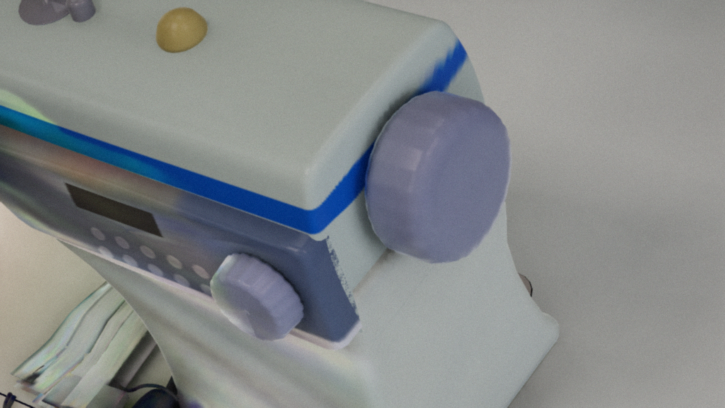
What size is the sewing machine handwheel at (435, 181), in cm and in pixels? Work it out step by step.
Physical size ≈ 7.1 cm
Opposite edges: (411, 256), (464, 97)
Apparent size = sqrt((464 - 411)^2 + (256 - 97)^2) = 168 px
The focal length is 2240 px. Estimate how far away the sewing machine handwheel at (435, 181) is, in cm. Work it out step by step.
Depth = focal length * physical size / apparent size = 2240 * 7.1 / 168 = 94.7 cm
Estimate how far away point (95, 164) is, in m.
0.997
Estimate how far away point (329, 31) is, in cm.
97.2
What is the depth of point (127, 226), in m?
1.001
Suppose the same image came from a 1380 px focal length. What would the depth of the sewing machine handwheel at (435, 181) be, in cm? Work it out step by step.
Depth = focal length * physical size / apparent size = 1380 * 7.1 / 168 = 58.3 cm
